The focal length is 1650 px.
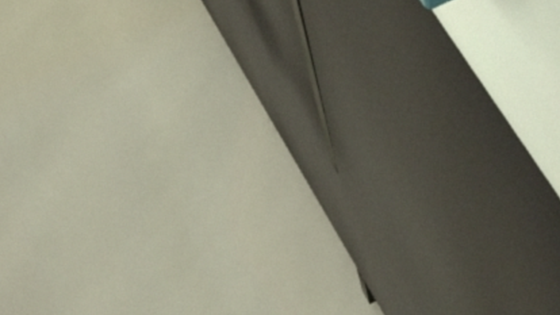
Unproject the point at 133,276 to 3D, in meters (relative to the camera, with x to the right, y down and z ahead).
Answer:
(-0.098, 0.080, 1.126)

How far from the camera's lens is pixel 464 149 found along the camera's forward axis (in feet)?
1.990

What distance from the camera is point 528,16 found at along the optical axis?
1.454 feet

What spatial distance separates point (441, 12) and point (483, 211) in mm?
119

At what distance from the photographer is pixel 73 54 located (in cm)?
122.7

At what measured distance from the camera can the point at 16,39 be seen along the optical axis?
124.2 cm

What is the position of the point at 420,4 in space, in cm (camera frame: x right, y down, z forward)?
(4.8, -5.3, 56.8)

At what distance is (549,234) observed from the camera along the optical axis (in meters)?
0.545

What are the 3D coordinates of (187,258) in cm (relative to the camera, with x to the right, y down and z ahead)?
(-6.2, 6.8, 112.6)

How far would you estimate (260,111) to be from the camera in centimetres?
117.7

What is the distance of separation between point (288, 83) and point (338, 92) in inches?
5.87

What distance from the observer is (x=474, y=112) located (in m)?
0.567

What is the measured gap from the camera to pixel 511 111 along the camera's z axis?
504mm

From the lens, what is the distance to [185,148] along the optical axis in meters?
1.171
